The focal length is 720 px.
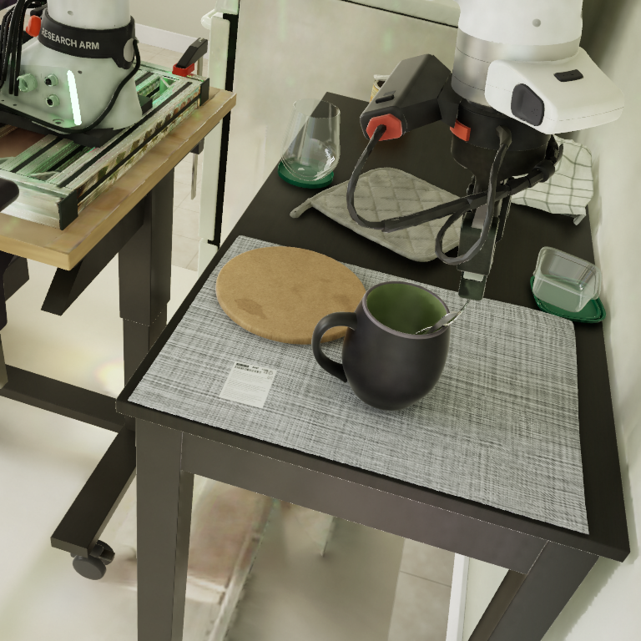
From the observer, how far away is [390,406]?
2.360ft

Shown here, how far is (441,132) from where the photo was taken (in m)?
1.330

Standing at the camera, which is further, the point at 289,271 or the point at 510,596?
the point at 289,271

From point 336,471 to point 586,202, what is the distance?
0.687 m

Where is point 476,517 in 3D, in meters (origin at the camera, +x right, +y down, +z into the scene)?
(0.147, 0.186, 0.673)

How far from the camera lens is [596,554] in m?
0.664

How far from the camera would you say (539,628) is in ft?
2.529

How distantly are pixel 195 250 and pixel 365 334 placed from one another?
5.228 feet

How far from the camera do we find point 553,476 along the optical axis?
705 millimetres

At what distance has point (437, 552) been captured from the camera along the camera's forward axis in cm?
149.6

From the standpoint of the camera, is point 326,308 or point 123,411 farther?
point 326,308

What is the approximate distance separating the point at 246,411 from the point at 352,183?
11.79 inches

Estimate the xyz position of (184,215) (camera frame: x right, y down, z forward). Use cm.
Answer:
(-44.4, -34.3, 234.6)

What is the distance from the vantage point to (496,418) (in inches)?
29.79

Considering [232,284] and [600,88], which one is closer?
[600,88]

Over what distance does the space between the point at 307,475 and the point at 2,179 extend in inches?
20.93

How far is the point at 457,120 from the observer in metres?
0.557
